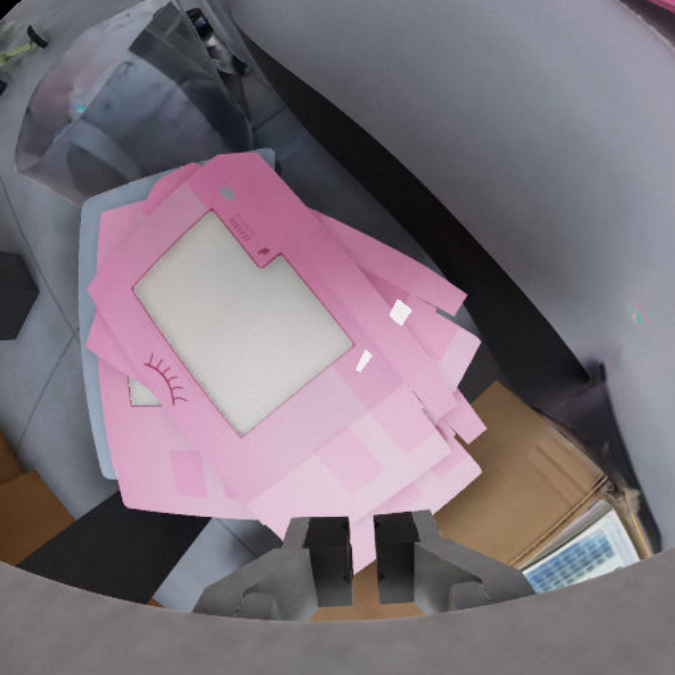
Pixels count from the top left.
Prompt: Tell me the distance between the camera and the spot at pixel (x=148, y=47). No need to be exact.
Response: Approximately 0.30 m.

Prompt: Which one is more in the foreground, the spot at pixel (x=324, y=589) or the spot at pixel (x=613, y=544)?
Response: The spot at pixel (x=324, y=589).

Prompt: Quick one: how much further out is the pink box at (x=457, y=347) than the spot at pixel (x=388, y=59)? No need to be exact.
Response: About 0.12 m.

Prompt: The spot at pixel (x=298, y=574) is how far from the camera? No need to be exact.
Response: The depth is 0.06 m.

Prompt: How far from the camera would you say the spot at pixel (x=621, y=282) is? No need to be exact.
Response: Approximately 0.13 m.

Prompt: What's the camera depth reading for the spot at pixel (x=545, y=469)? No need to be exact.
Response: Depth: 0.24 m.

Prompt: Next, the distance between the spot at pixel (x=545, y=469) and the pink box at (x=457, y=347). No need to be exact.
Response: Straight line: 0.13 m.

